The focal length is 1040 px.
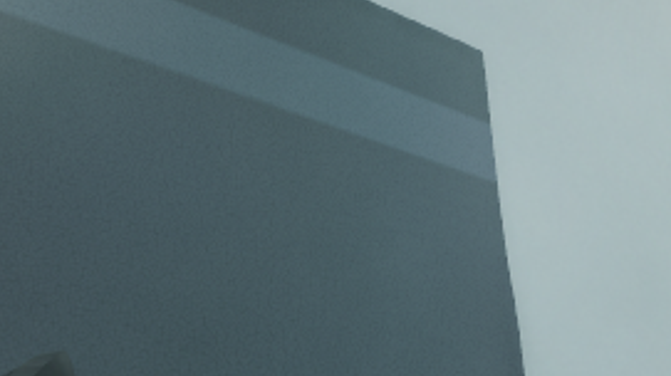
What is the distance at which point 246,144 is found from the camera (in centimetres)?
53.2

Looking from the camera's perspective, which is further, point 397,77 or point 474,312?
point 397,77

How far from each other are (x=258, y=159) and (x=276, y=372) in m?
0.11

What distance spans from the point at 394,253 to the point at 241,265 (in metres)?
0.10

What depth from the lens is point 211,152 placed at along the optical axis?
20.34 inches

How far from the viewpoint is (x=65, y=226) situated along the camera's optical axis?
45.3cm

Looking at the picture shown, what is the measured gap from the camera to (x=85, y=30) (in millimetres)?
502

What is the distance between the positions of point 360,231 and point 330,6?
0.14 metres

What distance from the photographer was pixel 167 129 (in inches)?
19.93

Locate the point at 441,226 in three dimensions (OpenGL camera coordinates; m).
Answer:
(0.061, -0.022, -0.592)

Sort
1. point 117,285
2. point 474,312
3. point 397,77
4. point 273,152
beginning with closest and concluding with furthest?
1. point 117,285
2. point 273,152
3. point 474,312
4. point 397,77

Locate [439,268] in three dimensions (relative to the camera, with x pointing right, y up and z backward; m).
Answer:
(0.058, -0.045, -0.576)

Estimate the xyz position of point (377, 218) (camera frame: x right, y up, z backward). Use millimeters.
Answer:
(23, -17, -564)

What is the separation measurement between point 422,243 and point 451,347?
60mm

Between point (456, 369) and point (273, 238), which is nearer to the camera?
point (273, 238)

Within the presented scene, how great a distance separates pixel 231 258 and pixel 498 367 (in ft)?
0.56

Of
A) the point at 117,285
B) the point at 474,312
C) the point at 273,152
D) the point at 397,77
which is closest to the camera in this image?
the point at 117,285

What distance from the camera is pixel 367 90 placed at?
60.2cm

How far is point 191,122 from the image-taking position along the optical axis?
1.696 feet

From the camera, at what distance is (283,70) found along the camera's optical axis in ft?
1.87

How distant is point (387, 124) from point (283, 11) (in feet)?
0.29

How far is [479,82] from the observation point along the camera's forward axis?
2.192ft

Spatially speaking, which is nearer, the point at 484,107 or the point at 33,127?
the point at 33,127
